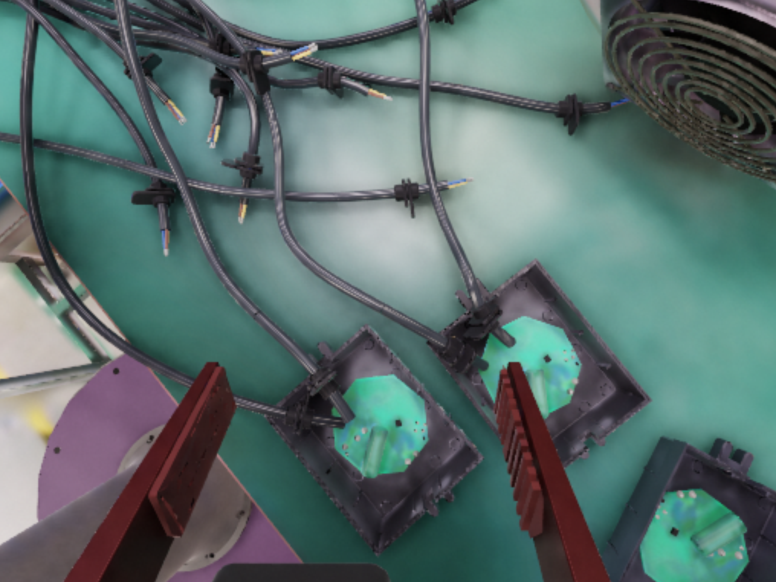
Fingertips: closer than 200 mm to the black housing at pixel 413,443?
yes

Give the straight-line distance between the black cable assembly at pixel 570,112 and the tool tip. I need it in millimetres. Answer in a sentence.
The black cable assembly at pixel 570,112 is located 194 mm from the end effector's fingertips.

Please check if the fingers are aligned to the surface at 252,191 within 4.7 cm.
no

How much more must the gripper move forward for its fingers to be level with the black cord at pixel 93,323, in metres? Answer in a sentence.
Moving straight along its axis, the tool tip reaches the level of the black cord at pixel 93,323 after 0.087 m.

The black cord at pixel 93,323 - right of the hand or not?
no

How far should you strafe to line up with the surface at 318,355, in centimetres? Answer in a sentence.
Compared with the fingertips, the surface at 318,355 sits off to the side by 3.7 cm left.

